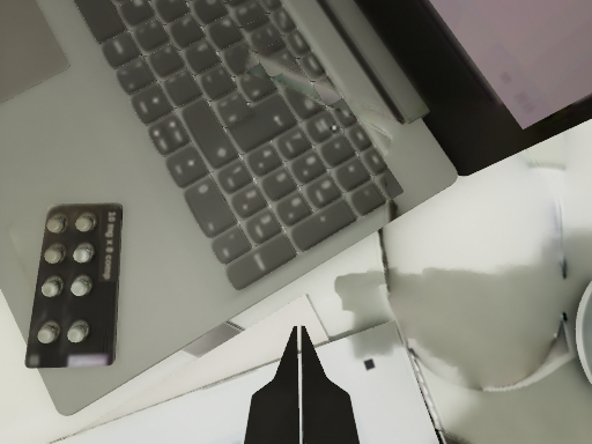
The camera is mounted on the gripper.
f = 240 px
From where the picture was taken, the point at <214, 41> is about 139 millimeters away.
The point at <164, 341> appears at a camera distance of 123 millimeters.
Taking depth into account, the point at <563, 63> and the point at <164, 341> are 211 millimeters apart.
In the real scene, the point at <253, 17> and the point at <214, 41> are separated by 27 millimeters, point to point.
